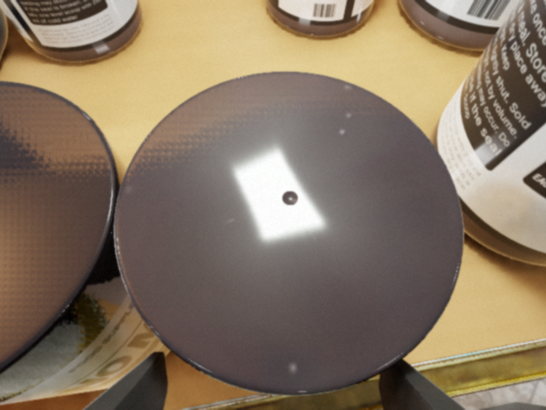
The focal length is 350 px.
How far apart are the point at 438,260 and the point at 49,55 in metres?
0.30

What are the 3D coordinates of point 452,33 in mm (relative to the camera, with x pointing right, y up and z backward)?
(136, 129, -259)

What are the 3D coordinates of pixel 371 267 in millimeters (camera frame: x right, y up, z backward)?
(24, -15, -84)

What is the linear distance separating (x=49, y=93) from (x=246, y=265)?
8.2 cm

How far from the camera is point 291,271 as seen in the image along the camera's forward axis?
0.08 metres

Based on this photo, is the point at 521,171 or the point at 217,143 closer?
the point at 217,143

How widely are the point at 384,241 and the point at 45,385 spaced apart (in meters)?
0.10

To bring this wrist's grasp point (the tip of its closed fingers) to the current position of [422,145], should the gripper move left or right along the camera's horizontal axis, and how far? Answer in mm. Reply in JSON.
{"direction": "right", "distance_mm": 43}

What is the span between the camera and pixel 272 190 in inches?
3.64

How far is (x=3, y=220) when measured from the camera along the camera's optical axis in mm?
89

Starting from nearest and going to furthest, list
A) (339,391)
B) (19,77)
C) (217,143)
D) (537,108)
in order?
(217,143) → (537,108) → (339,391) → (19,77)

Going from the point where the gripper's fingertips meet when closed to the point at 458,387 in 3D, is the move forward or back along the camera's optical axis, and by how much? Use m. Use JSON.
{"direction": "forward", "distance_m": 0.070}

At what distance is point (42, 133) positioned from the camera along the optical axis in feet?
0.33

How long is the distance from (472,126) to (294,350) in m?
0.15

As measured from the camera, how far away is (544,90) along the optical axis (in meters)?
0.12

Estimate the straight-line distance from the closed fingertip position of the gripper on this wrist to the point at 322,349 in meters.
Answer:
0.03

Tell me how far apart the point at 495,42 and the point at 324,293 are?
5.93 inches

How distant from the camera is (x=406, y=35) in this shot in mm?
281

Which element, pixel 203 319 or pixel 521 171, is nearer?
pixel 203 319

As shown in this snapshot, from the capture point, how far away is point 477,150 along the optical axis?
0.17 metres

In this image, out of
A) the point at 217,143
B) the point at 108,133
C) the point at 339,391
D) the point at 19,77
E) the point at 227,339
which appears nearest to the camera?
the point at 227,339

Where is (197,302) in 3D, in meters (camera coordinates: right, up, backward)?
(-0.017, -0.023, -0.081)

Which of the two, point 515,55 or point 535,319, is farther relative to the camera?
point 535,319

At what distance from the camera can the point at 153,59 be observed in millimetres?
268

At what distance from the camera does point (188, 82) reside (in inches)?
10.17

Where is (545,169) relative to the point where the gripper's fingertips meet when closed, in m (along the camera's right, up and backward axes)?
(0.110, 0.063, -0.035)

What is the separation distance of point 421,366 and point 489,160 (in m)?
0.11
